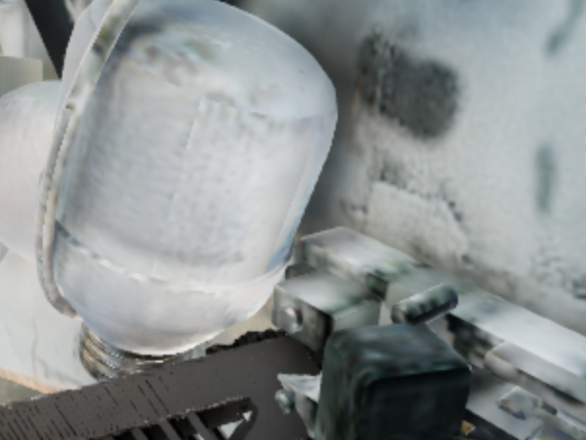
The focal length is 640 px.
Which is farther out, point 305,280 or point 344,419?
point 305,280
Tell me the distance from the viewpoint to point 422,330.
9.4 cm
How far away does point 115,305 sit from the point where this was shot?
12.0 cm
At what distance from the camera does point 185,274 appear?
11.7 cm
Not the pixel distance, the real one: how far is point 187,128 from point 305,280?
3.5 cm
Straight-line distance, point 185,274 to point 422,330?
4.5 cm
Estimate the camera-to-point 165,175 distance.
10.6 cm
